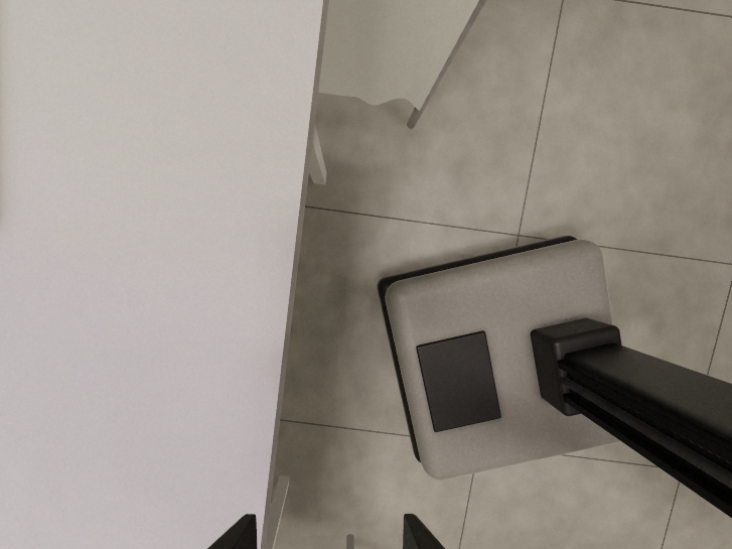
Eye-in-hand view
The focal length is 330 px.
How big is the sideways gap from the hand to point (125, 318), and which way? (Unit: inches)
Left by 3.8 in.

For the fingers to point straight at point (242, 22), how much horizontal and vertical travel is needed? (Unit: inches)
Left by 1.5 in / up by 6.8 in.

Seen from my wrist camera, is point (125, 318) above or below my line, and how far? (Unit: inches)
Up by 1.8 in.

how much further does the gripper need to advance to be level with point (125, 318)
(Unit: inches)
~2.6 in.

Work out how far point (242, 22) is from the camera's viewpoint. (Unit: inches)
~5.4 in.

